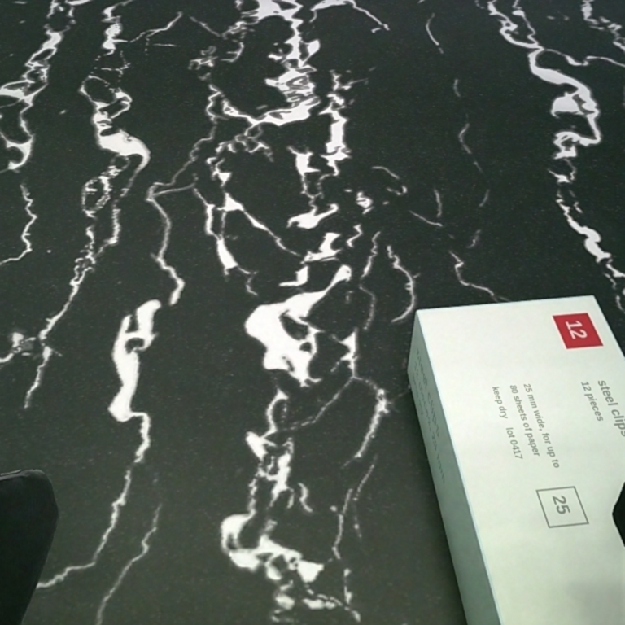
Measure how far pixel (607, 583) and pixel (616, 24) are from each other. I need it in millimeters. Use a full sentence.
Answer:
Pixel (616, 24) lies at a distance from pixel (607, 583) of about 349 mm.
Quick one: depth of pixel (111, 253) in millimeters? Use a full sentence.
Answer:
The camera is separated from pixel (111, 253) by 282 mm.
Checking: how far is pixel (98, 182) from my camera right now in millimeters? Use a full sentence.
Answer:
The image puts pixel (98, 182) at a depth of 312 mm.
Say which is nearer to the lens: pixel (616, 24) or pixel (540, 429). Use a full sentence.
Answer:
Checking pixel (616, 24) against pixel (540, 429), the one with less depth is pixel (540, 429).
